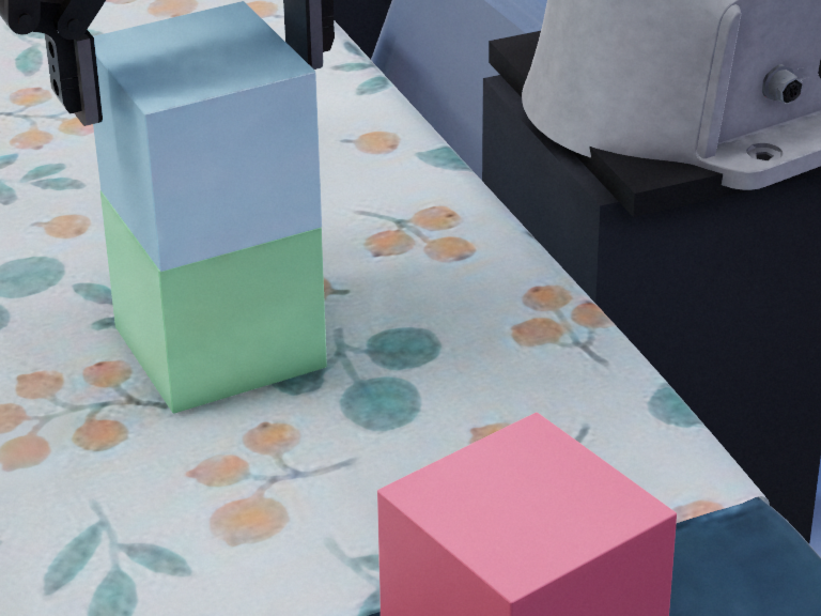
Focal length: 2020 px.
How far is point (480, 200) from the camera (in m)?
0.956
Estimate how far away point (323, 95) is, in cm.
104.8
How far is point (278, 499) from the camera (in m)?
0.778
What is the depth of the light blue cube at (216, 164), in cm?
81.8
